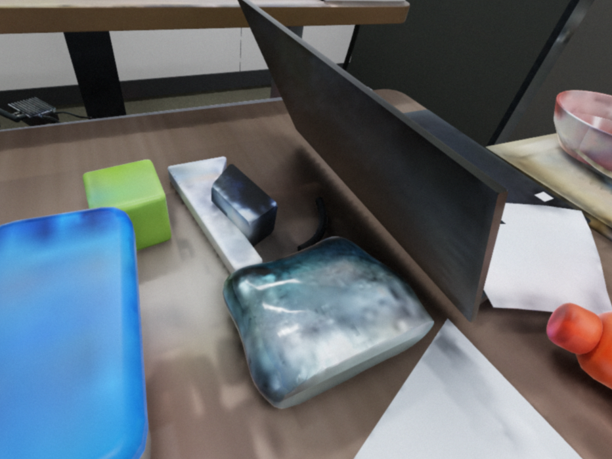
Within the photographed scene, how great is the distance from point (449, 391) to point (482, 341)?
0.05 m

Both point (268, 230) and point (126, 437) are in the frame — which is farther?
point (268, 230)

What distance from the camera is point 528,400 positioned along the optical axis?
246 millimetres

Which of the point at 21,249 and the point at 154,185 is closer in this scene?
the point at 21,249

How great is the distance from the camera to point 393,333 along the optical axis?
0.708ft

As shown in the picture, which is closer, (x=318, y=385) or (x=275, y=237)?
(x=318, y=385)

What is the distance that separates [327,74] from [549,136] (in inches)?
17.14

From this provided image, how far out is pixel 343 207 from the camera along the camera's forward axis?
13.67 inches

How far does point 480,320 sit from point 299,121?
239mm

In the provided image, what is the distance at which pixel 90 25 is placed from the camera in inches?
13.21

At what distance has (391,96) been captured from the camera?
551 mm

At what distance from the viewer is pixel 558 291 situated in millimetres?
296

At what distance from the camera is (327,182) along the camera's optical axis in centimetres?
37.2

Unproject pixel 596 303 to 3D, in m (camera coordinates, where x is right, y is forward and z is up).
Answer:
(0.227, 0.301, -0.056)

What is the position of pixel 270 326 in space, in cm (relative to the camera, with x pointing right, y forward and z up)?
(-2.1, 20.6, -5.5)

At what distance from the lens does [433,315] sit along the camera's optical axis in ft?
0.91

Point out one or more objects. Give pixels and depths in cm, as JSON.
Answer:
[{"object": "pouch", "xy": [335, 289], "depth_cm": 22.6}, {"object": "blue plastic case", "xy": [71, 314], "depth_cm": 15.7}, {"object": "small dark block", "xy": [230, 199], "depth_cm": 28.0}, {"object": "laptop", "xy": [418, 186], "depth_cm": 18.6}]

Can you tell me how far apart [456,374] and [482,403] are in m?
0.02
